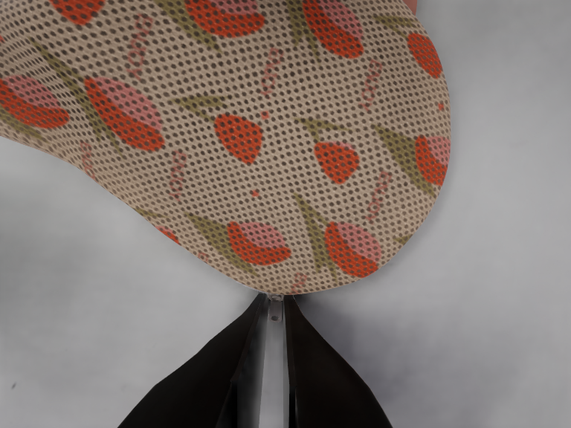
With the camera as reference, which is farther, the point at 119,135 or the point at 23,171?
the point at 23,171

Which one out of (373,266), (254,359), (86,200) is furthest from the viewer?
(86,200)

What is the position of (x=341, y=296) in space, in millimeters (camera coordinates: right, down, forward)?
(38, 55, 128)

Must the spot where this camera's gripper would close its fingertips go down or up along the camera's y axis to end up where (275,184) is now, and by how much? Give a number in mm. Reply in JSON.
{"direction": "up", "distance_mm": 79}

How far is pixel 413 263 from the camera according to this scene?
0.411 ft

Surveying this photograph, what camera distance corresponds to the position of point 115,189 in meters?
0.10

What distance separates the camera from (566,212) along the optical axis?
0.12 m

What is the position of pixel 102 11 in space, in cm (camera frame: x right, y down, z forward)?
(-7.5, -8.3, 7.8)

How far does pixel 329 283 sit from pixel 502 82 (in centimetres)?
16.6

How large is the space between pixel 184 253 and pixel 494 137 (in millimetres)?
216

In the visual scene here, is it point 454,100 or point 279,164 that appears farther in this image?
point 454,100

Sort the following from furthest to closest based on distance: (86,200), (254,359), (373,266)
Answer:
(86,200)
(373,266)
(254,359)

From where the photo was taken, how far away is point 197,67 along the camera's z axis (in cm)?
8.6

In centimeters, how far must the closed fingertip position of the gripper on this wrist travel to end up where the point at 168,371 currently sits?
9.1

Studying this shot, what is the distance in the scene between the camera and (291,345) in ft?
0.24

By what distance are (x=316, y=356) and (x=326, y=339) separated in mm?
75

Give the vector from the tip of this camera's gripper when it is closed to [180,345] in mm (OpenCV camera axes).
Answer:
(-67, 28, 11)

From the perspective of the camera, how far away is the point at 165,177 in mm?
95

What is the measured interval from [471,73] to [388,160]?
9.5cm

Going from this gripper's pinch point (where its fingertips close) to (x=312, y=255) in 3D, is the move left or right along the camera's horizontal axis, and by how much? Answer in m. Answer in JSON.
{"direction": "right", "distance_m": 0.020}

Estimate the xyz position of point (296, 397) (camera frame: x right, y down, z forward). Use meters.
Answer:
(0.003, 0.050, 0.052)

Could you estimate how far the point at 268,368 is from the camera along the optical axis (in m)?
0.13

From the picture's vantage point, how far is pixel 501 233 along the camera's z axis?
0.12 metres

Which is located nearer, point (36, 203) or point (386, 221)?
point (386, 221)

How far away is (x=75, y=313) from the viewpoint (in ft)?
0.44

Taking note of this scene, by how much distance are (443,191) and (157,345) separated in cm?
22.0

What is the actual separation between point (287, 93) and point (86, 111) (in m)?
0.10
